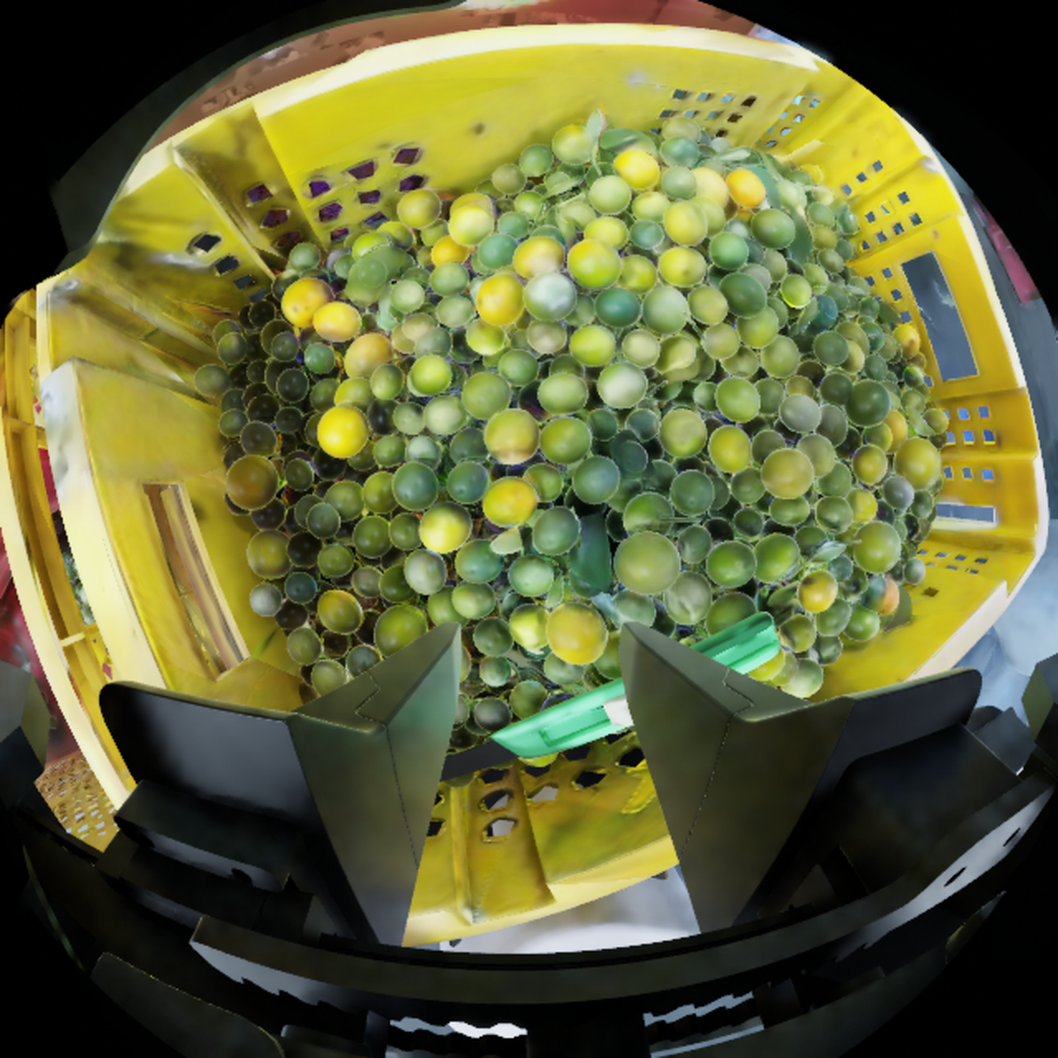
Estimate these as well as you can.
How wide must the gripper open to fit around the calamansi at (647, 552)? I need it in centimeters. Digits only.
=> 2.8
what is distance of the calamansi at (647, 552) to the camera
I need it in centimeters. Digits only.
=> 18.2
